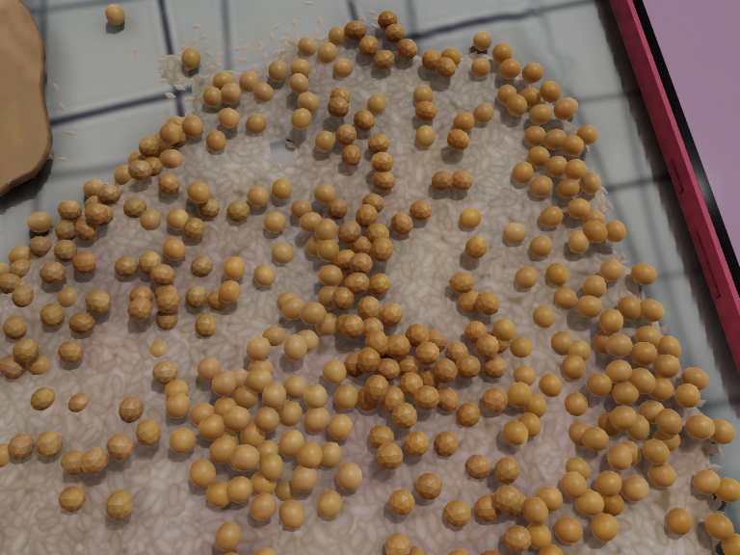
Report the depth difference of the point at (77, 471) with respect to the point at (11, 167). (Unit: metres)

-0.037

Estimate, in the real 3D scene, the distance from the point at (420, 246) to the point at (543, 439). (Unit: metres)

0.059

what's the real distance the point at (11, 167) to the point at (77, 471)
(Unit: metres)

0.091

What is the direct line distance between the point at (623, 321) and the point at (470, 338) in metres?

0.041

